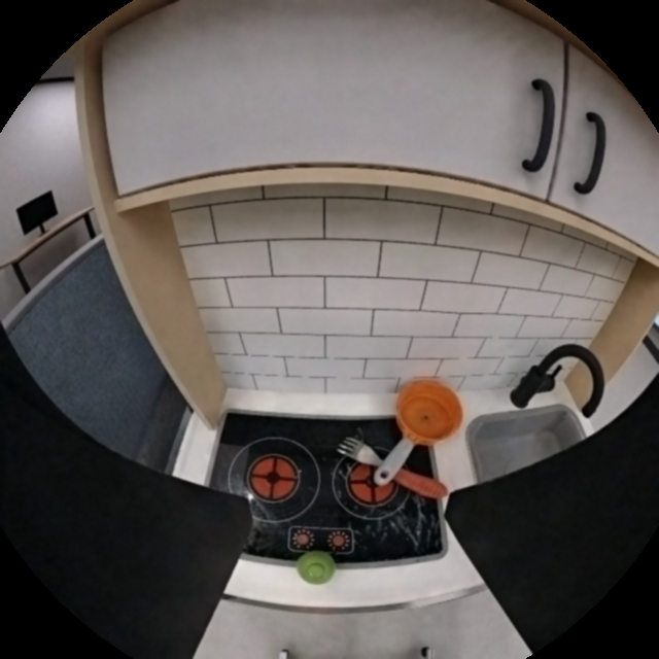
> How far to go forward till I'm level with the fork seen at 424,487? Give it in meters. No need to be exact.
0.16 m in the pointing direction.
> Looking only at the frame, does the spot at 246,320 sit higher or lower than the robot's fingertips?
The spot at 246,320 is higher in the frame.
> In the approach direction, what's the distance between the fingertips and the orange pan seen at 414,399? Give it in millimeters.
270 mm in the pointing direction.
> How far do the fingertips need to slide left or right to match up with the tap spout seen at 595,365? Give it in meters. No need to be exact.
Something like 0.31 m right.
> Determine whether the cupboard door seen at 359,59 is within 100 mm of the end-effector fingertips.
No.
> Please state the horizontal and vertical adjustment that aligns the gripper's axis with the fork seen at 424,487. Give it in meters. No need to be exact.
Aligning the claw with the fork seen at 424,487 in the gripper's frame takes 0.10 m right and 0.12 m down.
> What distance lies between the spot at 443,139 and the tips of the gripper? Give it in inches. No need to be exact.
The fingertips are 7 in from the spot at 443,139.
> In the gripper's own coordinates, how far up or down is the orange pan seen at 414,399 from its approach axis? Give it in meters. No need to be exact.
For the arm to point straight at the orange pan seen at 414,399, its up/down shift in the end effector's frame is 0.05 m down.
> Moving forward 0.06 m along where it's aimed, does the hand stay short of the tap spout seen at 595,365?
Yes.
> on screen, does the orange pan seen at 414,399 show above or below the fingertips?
In the image, the orange pan seen at 414,399 is above the fingertips.
